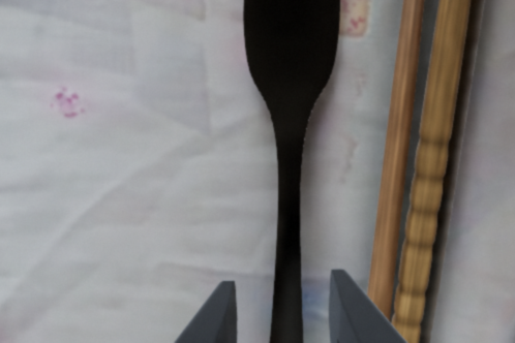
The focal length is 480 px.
To line the gripper up with the dark fork, it needs to move 0.7 centimeters to the right.
Only counting the approach direction, the wooden chopstick at (418, 224) is forward of the fingertip plane by 1.9 centimeters.
Centering the tool tip on the wooden chopstick at (418, 224) calls for a sideways translation of 3.4 centimeters to the right.
Along the tool axis, the dark fork sits beyond the tool tip by 3.7 centimeters.
The off-center distance of point (267, 16) from the gripper centerline is 0.4 centimeters to the left.
Relative to the end effector, point (325, 4) falls on the right.
